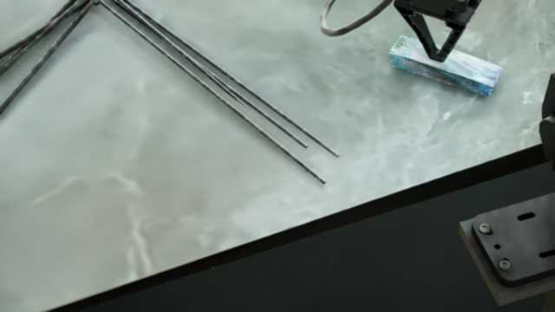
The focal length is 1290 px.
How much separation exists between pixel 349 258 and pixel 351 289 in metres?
0.059

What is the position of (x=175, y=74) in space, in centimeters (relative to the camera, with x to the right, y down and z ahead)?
(-9.6, -7.7, 121.2)

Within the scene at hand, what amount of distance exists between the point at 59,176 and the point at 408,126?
314 mm

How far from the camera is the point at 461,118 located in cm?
115.9

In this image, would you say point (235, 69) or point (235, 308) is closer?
point (235, 69)

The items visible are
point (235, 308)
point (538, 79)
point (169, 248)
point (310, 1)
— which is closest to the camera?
point (169, 248)

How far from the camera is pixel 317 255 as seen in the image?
2021mm

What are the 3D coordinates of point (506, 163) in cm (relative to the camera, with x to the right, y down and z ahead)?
(20.1, 0.7, 113.5)

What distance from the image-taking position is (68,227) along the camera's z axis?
1.099 metres

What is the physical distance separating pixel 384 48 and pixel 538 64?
0.144 metres

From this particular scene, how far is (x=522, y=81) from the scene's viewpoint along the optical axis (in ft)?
3.889

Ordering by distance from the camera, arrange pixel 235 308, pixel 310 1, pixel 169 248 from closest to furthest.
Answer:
pixel 169 248, pixel 310 1, pixel 235 308

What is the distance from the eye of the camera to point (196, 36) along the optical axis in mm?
1244

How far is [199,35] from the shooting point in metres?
1.245

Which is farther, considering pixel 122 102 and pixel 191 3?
pixel 191 3

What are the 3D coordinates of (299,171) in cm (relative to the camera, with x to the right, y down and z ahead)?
(1.9, 1.3, 112.7)

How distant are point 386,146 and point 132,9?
29.9 centimetres

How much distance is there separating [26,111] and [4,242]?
0.498 feet

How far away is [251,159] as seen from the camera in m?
1.139

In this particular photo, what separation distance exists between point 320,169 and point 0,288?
29.1 cm

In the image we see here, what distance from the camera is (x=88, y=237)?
109.0 centimetres

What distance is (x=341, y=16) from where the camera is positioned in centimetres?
125.2

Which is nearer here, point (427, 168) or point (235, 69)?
point (427, 168)
